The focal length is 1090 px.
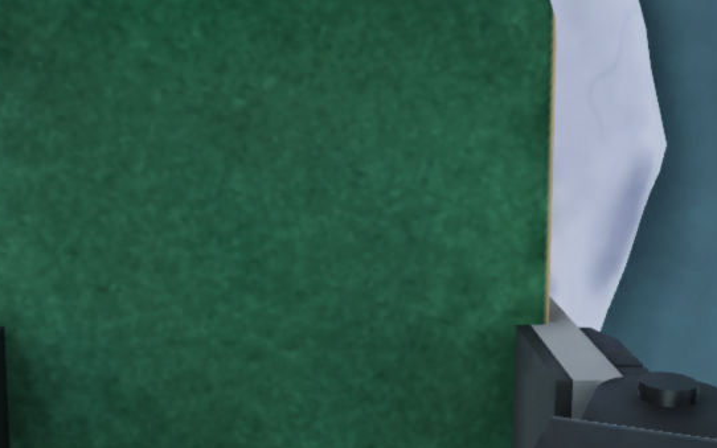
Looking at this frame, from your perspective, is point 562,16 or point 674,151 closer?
point 562,16

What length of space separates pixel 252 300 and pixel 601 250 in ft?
0.23

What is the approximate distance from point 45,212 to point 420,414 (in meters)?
0.05

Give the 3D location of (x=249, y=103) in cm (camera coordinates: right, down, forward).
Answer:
(-1.2, -1.3, 11.5)

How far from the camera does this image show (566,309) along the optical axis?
0.17 metres

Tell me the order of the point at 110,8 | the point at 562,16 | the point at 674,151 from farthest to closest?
the point at 674,151
the point at 562,16
the point at 110,8

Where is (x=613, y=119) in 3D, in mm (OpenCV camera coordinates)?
(38, -16, 164)

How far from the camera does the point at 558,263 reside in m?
0.16

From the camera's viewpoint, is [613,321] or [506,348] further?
[613,321]

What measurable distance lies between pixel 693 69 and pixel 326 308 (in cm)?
9.5

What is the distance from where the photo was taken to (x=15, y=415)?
0.12m

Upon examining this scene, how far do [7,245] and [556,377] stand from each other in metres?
0.06

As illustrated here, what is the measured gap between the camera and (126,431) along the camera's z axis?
12.1 centimetres

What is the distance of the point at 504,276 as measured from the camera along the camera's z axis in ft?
0.39

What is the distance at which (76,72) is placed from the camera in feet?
0.37

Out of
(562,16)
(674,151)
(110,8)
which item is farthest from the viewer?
(674,151)

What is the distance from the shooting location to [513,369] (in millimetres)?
122

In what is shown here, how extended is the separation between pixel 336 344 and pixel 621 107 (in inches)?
2.69

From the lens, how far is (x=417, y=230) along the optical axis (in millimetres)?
118

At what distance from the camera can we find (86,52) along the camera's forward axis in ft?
0.37

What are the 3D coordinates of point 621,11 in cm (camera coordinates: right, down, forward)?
(3.9, -3.2, 16.3)

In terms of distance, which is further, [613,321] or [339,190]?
[613,321]

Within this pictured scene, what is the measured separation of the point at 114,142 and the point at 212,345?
0.97 inches
